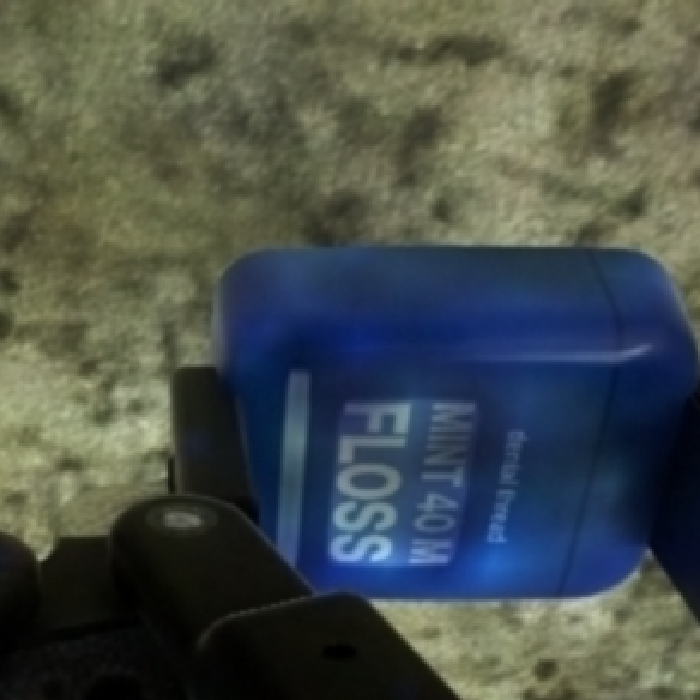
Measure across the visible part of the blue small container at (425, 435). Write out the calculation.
Real span ≈ 4.2 cm
Edges: (454, 244), (454, 601)
Span in pixels = 601 - 244 = 357 px
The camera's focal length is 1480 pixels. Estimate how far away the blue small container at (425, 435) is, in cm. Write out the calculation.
Depth = focal length × real span / span in pixels = 1480 × 4.2 / 357 = 17.4 cm
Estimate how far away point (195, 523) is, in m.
0.12
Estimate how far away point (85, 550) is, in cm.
13.4
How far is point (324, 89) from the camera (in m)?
0.21
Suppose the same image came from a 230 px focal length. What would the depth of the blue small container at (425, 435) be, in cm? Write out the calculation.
Depth = focal length × real span / span in pixels = 230 × 4.2 / 357 = 2.7 cm
